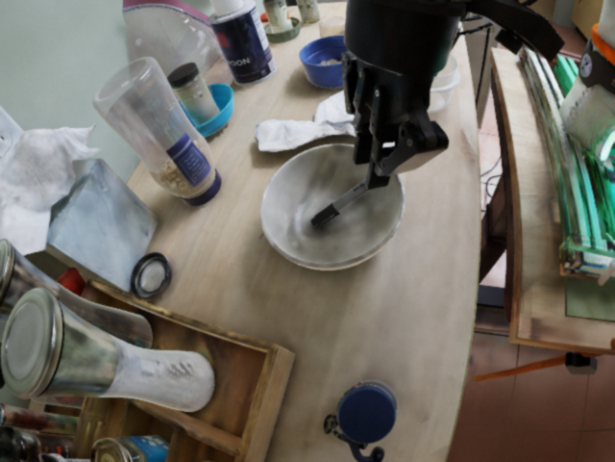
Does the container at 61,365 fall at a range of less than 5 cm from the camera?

no

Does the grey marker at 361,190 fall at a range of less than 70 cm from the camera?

yes

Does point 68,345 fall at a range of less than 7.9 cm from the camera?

no

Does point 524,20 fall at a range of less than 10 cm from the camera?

no

